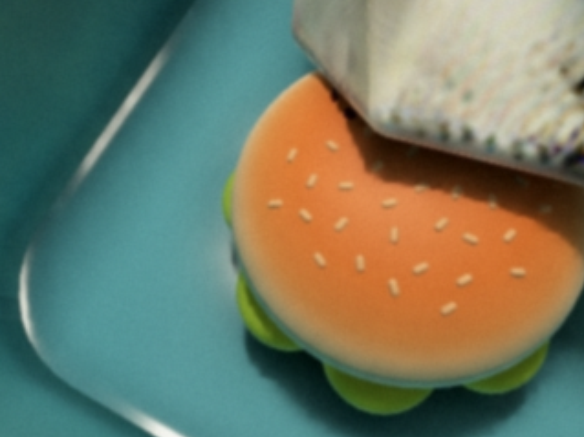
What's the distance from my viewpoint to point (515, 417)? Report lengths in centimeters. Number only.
10.5
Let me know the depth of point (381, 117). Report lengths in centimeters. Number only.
7.9
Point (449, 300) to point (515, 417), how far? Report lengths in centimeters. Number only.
3.4
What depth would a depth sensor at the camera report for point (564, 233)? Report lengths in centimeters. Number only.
8.8
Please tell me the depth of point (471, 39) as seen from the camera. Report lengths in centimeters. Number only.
7.3
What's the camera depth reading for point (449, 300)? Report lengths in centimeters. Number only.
8.3
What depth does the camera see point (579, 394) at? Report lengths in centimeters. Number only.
10.6
